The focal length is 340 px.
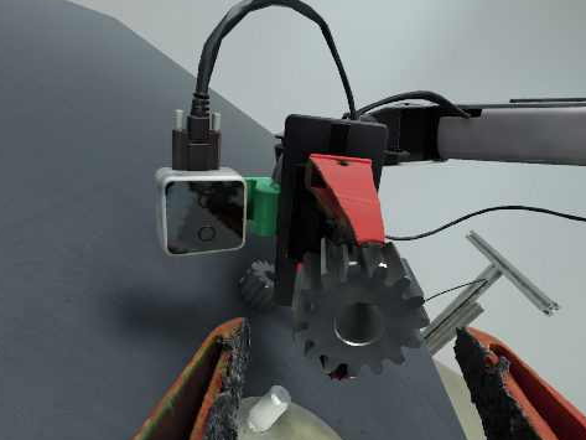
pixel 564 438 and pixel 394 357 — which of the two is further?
pixel 394 357

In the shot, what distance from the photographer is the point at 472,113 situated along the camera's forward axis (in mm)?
456

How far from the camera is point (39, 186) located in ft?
0.916

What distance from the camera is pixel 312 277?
0.107 m

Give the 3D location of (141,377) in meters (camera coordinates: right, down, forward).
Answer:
(-0.084, 0.089, 0.200)

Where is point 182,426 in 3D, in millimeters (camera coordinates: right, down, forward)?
(-22, 43, 72)

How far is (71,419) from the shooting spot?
6.49 inches

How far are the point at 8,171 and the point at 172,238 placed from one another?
0.185m

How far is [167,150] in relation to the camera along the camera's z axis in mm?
484

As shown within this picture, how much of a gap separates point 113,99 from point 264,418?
0.484m

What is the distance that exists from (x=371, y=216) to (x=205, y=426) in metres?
0.071

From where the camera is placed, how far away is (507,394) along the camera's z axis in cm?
6.6

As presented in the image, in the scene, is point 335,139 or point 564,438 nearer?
point 564,438

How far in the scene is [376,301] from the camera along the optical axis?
0.099 meters

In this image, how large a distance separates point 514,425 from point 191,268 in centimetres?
27.6

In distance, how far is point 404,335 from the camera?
10.3cm

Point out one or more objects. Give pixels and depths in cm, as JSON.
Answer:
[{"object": "metal planetary gear", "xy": [359, 290], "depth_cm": 9.8}]
